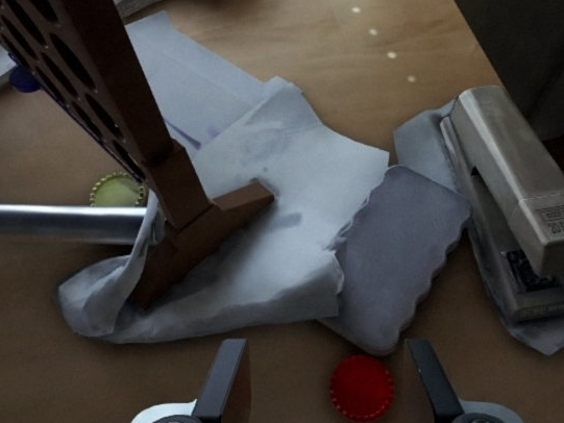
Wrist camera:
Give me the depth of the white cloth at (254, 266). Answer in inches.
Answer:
10.9 inches
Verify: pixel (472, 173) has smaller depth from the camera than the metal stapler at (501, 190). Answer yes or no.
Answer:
no
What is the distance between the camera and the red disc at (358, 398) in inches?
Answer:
9.6 inches
